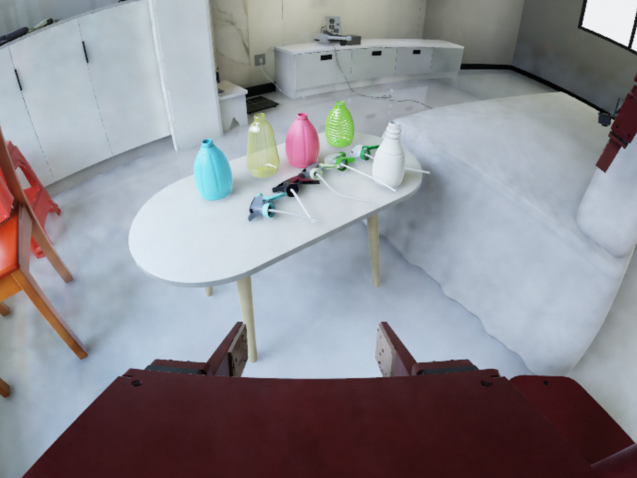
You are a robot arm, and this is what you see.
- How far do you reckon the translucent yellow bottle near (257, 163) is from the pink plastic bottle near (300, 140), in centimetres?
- 12.0 cm.
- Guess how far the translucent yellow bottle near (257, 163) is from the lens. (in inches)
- 31.8 in.
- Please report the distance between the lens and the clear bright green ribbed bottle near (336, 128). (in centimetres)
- 93.3 cm.
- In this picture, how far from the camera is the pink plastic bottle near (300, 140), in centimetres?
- 83.1 cm.
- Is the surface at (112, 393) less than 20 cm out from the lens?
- Yes.
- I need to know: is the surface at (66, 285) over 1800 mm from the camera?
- No.
